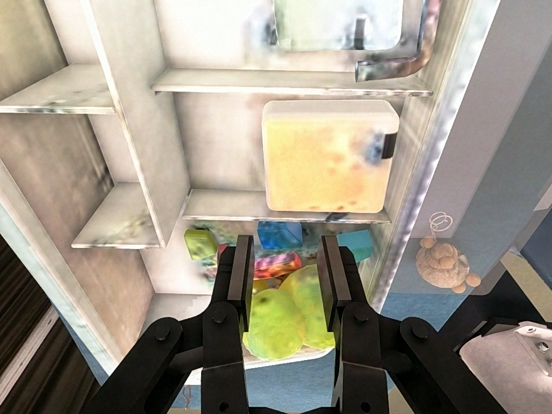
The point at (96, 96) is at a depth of 95 millimetres.
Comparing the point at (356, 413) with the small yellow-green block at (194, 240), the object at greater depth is the small yellow-green block at (194, 240).
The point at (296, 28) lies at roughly 94 millimetres from the camera.
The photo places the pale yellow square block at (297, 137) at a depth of 118 millimetres.
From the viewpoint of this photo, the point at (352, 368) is 89 millimetres away.
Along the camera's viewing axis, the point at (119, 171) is 153 millimetres out.
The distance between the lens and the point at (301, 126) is 116 millimetres.
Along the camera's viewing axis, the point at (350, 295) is 115 millimetres out.
